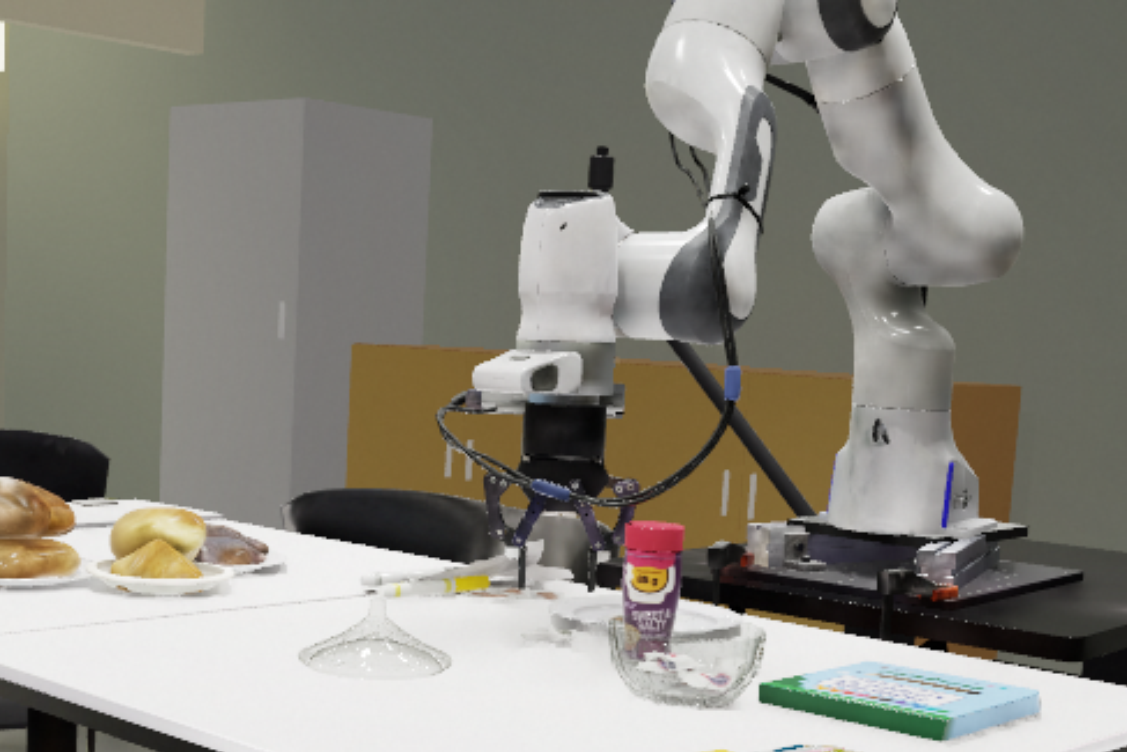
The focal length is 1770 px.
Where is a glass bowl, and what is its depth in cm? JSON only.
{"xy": [697, 674], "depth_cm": 133.0}
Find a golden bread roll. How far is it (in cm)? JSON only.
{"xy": [128, 540], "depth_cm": 178.0}
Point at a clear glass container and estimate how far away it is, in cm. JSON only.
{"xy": [382, 646], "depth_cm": 141.5}
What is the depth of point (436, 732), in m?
1.232
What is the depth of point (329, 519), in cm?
234.0
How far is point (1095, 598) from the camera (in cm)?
197.6
